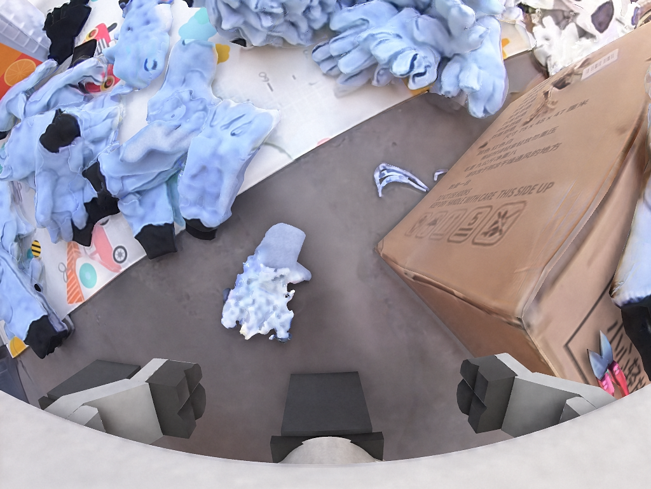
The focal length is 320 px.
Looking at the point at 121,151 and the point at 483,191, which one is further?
the point at 121,151

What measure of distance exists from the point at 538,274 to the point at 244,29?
1.748ft

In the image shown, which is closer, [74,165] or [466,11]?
[466,11]

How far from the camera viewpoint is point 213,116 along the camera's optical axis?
0.51m

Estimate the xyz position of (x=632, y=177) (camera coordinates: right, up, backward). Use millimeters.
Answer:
(201, 43, -133)

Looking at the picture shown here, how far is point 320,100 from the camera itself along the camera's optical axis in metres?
0.57

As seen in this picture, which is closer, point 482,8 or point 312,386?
point 482,8

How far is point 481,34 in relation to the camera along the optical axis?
35.2 cm

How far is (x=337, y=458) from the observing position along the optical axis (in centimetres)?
36.9

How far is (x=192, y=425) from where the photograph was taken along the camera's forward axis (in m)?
0.07

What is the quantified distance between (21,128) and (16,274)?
12.75 inches

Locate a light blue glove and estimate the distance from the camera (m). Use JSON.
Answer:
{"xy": [253, 292], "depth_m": 0.552}

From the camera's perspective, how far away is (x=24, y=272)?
1.661 feet

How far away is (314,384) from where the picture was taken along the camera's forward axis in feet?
1.87

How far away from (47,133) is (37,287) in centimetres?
41.3

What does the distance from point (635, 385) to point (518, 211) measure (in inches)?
7.10

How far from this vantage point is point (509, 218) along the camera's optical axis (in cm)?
23.3

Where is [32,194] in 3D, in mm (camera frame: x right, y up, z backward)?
(-762, 130, -564)

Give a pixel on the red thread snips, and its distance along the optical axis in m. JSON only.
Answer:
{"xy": [603, 367], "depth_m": 0.135}
